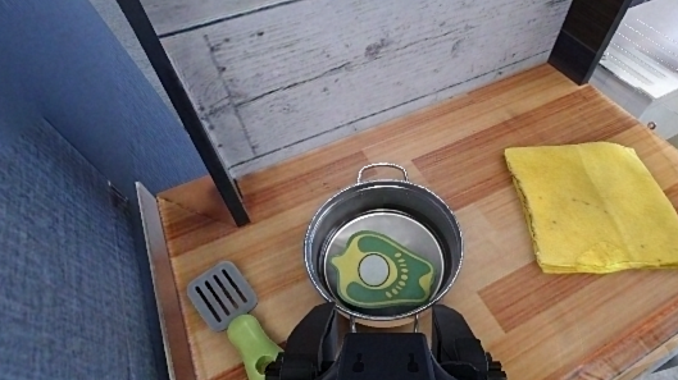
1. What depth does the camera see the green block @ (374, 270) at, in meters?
Roughly 0.225 m.
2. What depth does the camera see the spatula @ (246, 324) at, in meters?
Roughly 0.215 m.
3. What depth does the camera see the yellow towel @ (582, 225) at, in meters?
Roughly 0.262 m.
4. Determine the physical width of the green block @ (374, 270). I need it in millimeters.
I'd say 63 mm.
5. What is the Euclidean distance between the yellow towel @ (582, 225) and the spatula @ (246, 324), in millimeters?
Looks like 236 mm.
